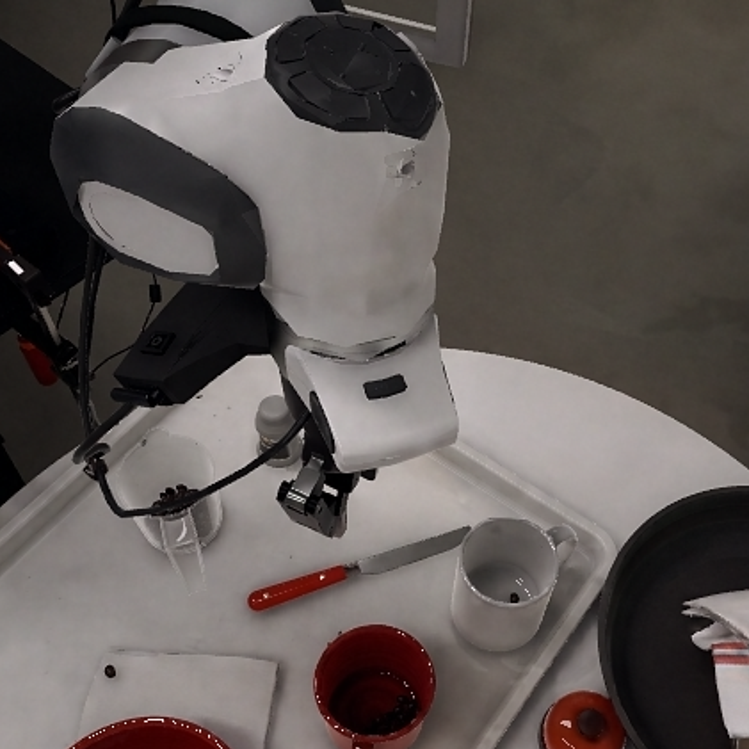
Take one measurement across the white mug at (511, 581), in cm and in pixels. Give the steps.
Physical span ≈ 8.1 cm
Endpoints: (457, 557), (549, 598)
Apparent span = √((549 - 457)² + (598 - 557)²) = 101 px
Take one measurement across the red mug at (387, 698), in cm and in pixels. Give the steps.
Physical span ≈ 8.7 cm
Endpoints: (325, 722), (435, 680)
Apparent span = √((435 - 325)² + (722 - 680)²) = 118 px
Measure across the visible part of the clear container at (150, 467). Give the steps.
Physical span ≈ 7.8 cm
Endpoints: (115, 479), (208, 448)
Apparent span = √((208 - 115)² + (479 - 448)²) = 98 px
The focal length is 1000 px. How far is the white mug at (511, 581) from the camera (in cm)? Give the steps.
Depth = focal length · physical span / apparent span = 1000 · 8.1 / 101 = 80.2 cm
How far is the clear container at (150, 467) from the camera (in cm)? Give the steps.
Depth = focal length · physical span / apparent span = 1000 · 7.8 / 98 = 79.6 cm
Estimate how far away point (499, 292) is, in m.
2.06
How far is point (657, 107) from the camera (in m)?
2.43
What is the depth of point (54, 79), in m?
0.97
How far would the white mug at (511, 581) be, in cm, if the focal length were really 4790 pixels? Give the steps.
Depth = focal length · physical span / apparent span = 4790 · 8.1 / 101 = 384.1 cm
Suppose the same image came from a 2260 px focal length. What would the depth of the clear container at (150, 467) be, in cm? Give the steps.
Depth = focal length · physical span / apparent span = 2260 · 7.8 / 98 = 179.9 cm
